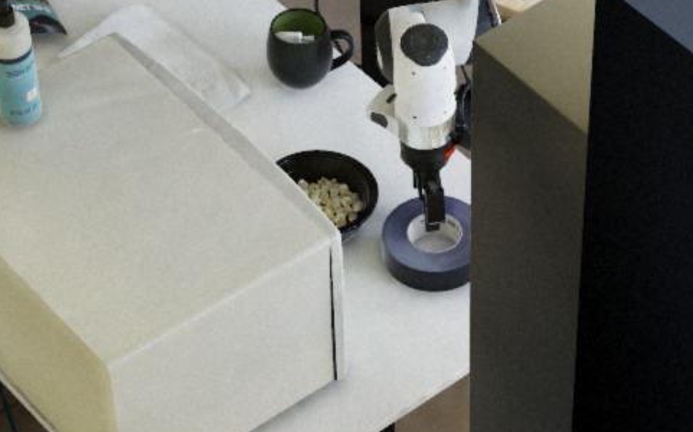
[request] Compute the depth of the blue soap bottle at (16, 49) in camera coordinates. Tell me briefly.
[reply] Depth: 3.52 m.
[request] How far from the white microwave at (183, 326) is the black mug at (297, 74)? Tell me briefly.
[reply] That's roughly 0.78 m.
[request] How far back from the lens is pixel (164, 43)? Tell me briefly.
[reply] I'd say 4.18 m.
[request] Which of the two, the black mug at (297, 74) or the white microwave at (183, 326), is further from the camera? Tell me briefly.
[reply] I think the black mug.
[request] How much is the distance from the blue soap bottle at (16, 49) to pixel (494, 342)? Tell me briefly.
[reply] That's roughly 1.33 m.
